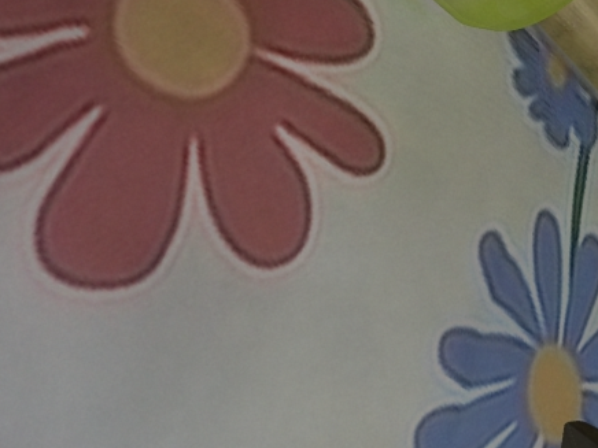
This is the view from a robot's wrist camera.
Q: How far is the surface at column 242, row 80 from where the picture was taken, in inches? Answer in JSON.
A: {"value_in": 8.5}
Q: Say which is nearer to the lens: the surface at column 313, row 71 or the surface at column 19, row 230. Answer in JSON.
A: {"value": "surface at column 19, row 230"}
Q: Let me know whether the surface at column 54, row 145 is farther from the camera than 10 inches. Answer in JSON.
A: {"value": false}
